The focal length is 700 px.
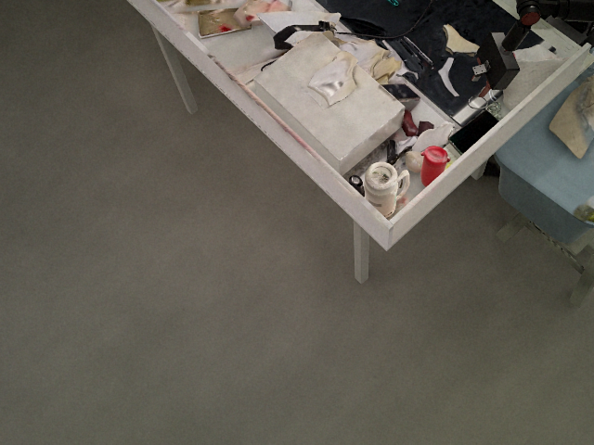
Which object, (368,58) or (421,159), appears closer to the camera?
(421,159)

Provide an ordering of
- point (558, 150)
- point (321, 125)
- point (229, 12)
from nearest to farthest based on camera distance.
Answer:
point (321, 125), point (558, 150), point (229, 12)

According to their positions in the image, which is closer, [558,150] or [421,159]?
[421,159]

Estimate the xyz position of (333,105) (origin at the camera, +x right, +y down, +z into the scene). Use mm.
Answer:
(107, -343, 2032)

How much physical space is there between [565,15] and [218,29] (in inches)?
42.88

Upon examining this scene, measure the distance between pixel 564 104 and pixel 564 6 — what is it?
452mm

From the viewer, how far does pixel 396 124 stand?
81.28 inches

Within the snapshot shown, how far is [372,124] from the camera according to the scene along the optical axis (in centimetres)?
199.5

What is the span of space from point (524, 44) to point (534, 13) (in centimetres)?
39.9

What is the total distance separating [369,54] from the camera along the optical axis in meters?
2.195

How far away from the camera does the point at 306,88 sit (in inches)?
81.19

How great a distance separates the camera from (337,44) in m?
2.231

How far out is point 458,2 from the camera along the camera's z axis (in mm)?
2271

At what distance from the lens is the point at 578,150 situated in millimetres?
2121

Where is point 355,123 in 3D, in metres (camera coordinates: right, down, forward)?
(0.167, -0.284, 2.001)

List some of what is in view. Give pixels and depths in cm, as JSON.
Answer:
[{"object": "crumpled white scrap", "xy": [448, 129], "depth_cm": 206.1}, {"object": "brown tray", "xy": [221, 25], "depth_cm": 232.5}]

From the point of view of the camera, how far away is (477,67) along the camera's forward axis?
2.000m

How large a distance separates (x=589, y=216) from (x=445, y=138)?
1.569 ft
